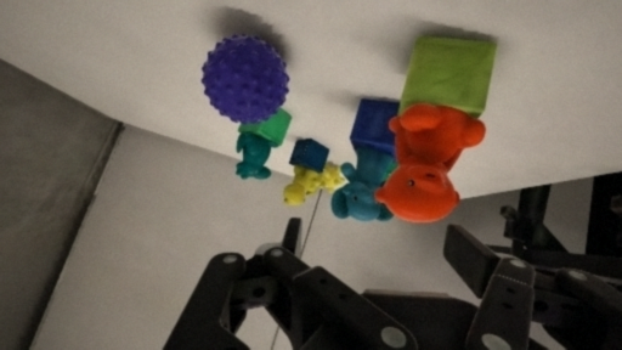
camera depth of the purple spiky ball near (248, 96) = 23 centimeters.
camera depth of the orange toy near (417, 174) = 18 centimeters.
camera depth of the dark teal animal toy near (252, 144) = 38 centimeters.
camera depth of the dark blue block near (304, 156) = 50 centimeters.
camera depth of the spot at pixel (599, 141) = 25 centimeters.
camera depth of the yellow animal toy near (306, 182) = 51 centimeters.
